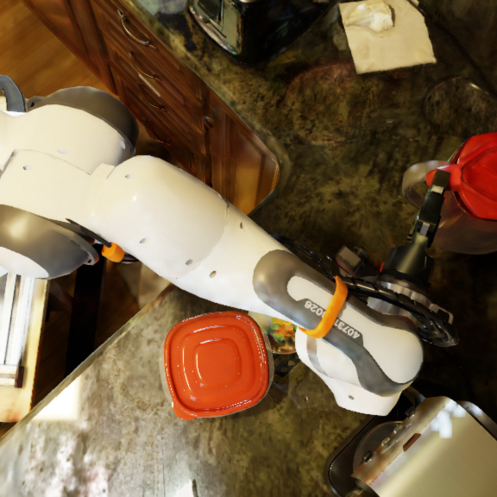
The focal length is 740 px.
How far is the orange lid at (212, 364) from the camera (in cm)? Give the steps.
Real size ≈ 15.9 cm
Endpoints: (165, 374), (267, 353)
Apparent size = √((267 - 165)² + (374 - 353)²) = 104 px
Distance = focal length × real size / apparent size = 740 × 15.9 / 104 = 113.1 cm
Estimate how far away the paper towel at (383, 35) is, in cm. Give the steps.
Real size ≈ 15.6 cm
Endpoints: (348, 41), (425, 28)
Apparent size = √((425 - 348)² + (41 - 28)²) = 78 px
Distance = focal length × real size / apparent size = 740 × 15.6 / 78 = 148.0 cm
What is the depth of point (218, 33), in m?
1.329
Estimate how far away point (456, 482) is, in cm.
91.1
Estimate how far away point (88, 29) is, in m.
1.818
